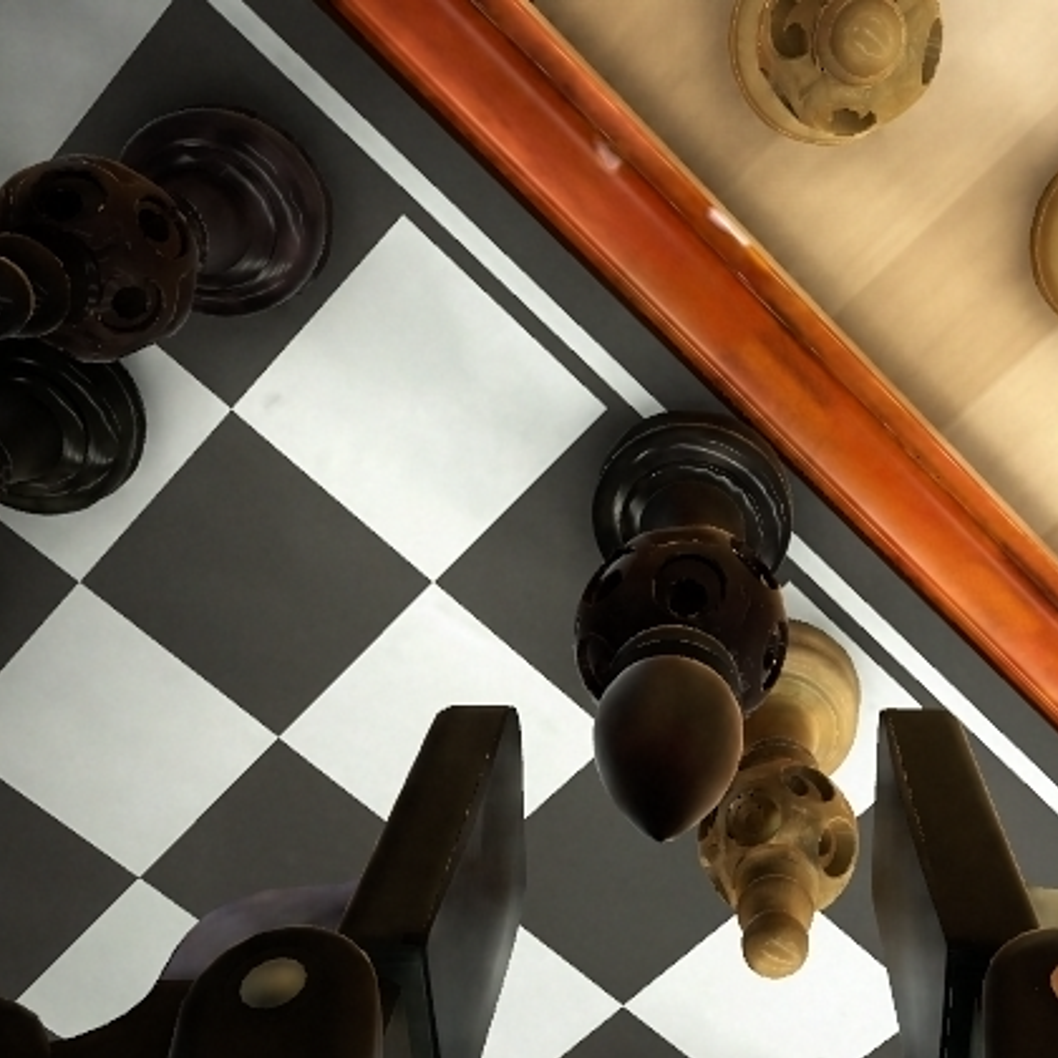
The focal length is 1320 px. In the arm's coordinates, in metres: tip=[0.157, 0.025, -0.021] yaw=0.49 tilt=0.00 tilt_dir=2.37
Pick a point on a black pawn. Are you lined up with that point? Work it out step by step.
Black pawn: pixel (187, 233)
Where the gripper would land: (704, 676)
Gap right in the picture ~ -0.057 m
Gap up in the picture ~ 0.046 m
Picture right, in the arm's axes = (cos(yaw), sin(yaw)) = (cos(0.49), sin(0.49)) = (0.882, 0.471)
Picture up, in the arm's axes = (-sin(yaw), cos(yaw)) = (-0.471, 0.882)
Move = gap right * picture right + gap up * picture up = -0.057 * (0.882, 0.471) + 0.046 * (-0.471, 0.882) = (-0.072, 0.014) m
Goal = tip + move = (0.157, 0.025) + (-0.072, 0.014) = (0.085, 0.039) m
Length of the move = sqrt((-0.072)**2 + 0.014**2) = 0.073 m
Lined up (within 0.02 m)? 0.073 >= 0.02, so no
